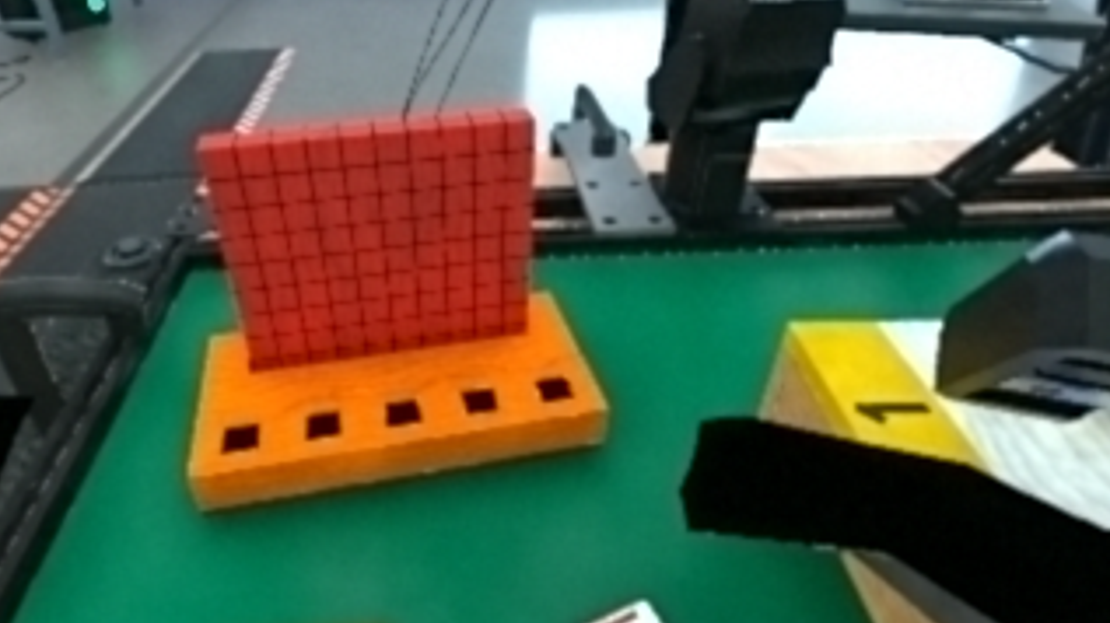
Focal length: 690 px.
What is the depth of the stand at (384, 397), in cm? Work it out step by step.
Real size ≈ 18.3 cm
Edges: (196, 429), (584, 364)
Size in the image = √((584 - 196)² + (429 - 364)²) = 393 px
Distance from the camera = focal length × real size / size in the image = 690 × 18.3 / 393 = 32.1 cm
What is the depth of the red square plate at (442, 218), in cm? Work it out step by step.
Real size ≈ 13.9 cm
Edges: (224, 254), (531, 227)
Size in the image = √((531 - 224)² + (254 - 227)²) = 308 px
Distance from the camera = focal length × real size / size in the image = 690 × 13.9 / 308 = 31.1 cm
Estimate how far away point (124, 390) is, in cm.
37.0
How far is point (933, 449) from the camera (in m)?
0.214
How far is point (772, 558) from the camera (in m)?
0.283
